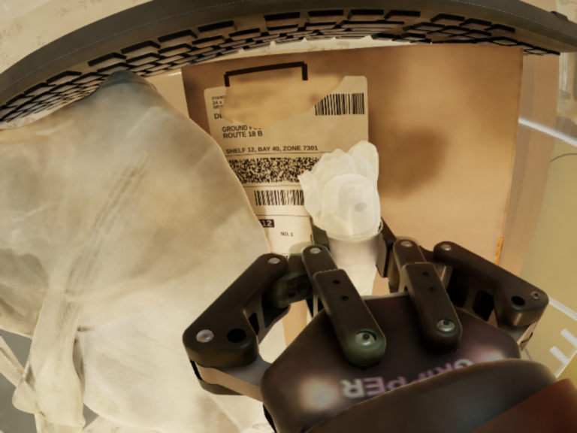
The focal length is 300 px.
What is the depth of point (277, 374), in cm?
7.2
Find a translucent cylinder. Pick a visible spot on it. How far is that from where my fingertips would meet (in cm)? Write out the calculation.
Where the fingertips would meet: pixel (343, 229), depth ≈ 17.4 cm
Translucent cylinder: pixel (345, 199), depth ≈ 14.0 cm
Ahead = object depth - fingertip depth = 14.0 - 17.4 = -3.4 cm
Right of the fingertips ≈ -0.6 cm
Down from the fingertips ≈ -1.6 cm
Total distance = √(ahead² + right² + down²) = √((-3.4)² + (-0.6)² + (-1.6)²) = 3.8 cm
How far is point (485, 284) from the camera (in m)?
0.101
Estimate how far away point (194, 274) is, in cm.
13.4
